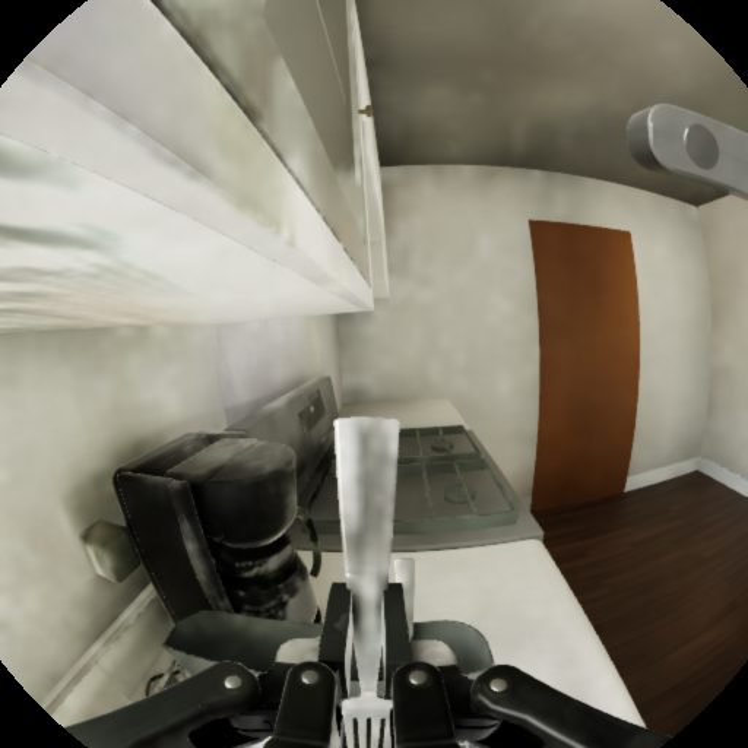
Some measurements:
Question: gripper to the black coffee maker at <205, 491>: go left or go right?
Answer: left

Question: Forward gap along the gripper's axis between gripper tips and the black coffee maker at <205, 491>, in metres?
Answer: 0.169 m

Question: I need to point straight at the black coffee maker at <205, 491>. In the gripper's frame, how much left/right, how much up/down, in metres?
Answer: left 0.159 m; down 0.041 m

